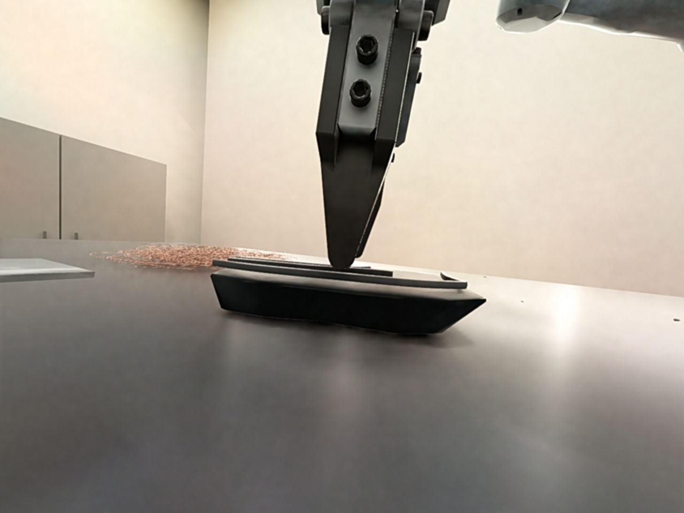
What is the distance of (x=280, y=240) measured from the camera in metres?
1.782

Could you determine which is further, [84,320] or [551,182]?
[551,182]

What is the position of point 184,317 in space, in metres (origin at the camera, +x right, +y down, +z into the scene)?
(-0.066, 0.026, 0.101)

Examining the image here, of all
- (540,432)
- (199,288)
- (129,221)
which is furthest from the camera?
(129,221)

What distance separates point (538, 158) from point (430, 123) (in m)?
0.535

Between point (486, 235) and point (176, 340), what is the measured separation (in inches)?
52.63

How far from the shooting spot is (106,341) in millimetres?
75

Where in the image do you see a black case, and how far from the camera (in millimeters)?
[435,295], 89 millimeters

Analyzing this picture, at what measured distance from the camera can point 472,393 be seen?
62 mm

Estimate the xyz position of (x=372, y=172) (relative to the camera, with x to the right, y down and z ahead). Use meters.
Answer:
(0.008, -0.022, 0.064)

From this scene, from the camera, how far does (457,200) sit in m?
1.227

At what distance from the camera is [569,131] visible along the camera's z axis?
40.28 inches

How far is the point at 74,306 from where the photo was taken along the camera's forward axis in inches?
4.08

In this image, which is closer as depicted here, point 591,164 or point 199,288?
point 199,288

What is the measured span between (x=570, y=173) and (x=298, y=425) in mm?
1440

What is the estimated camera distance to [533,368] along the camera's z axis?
7.8cm

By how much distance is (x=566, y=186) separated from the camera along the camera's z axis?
1032 mm

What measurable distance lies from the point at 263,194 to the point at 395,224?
106.9cm
